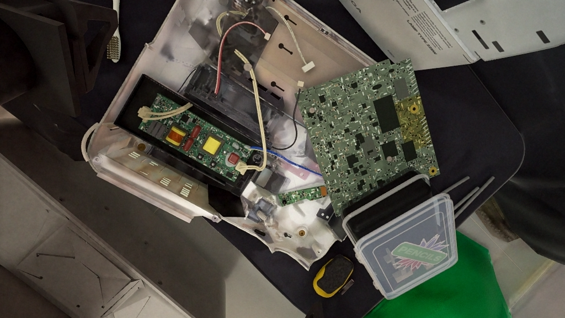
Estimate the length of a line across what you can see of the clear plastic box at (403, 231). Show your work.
Physical size ≈ 11.0 cm
Opposite edges: (357, 258), (452, 203)
Size in pixels = √((452 - 357)² + (258 - 203)²) = 110 px
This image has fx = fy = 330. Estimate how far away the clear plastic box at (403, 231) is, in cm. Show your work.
Distance = focal length × physical size / size in pixels = 330 × 11.0 / 110 = 33.0 cm
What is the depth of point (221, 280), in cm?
64.3
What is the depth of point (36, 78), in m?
0.22
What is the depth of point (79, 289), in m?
0.43
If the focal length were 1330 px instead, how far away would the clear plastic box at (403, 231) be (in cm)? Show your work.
Distance = focal length × physical size / size in pixels = 1330 × 11.0 / 110 = 133.0 cm
